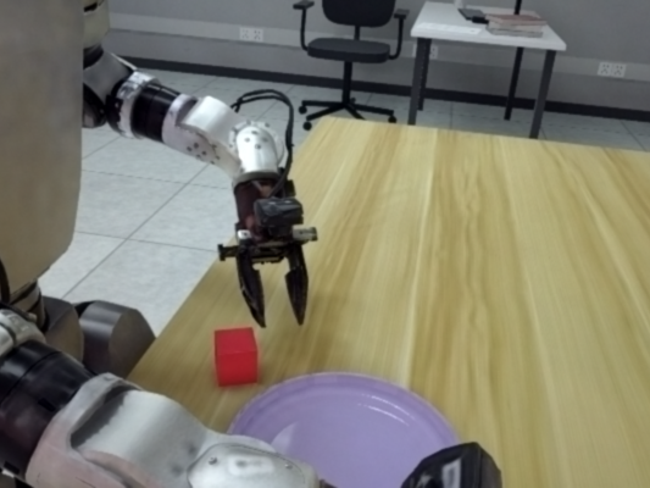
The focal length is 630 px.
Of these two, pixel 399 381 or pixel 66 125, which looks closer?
pixel 66 125

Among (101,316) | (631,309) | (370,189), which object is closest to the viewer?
(101,316)

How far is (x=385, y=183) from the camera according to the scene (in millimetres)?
1112

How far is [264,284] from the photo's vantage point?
0.780m

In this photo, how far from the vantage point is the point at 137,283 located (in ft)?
7.024

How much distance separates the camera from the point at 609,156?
1328 millimetres

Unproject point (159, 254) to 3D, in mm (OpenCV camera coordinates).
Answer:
(-608, 38, 2332)

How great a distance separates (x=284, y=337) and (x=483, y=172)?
0.658 metres

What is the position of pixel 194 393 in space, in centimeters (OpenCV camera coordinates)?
(-12.3, 14.0, 59.7)

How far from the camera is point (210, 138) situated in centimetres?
62.0

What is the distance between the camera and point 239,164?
62.3 centimetres

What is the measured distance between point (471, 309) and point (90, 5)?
51.7cm

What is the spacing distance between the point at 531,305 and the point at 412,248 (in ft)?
0.624

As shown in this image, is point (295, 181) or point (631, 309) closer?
point (631, 309)

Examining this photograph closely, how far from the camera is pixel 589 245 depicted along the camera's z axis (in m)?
0.932

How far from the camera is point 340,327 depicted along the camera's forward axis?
0.707 m

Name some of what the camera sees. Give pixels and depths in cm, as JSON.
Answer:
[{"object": "red cube block", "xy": [243, 344], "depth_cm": 60.2}]

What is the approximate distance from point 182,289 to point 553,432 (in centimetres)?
169.3
